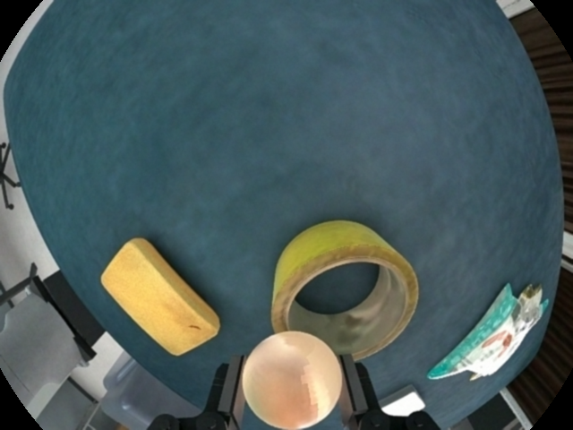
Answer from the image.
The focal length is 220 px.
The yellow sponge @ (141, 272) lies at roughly 152 mm from the camera.
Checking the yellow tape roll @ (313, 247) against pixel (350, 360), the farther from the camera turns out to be the yellow tape roll @ (313, 247).
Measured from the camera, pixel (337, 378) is 80 mm away.
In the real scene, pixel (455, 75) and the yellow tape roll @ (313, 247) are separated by 205 mm, point to point.
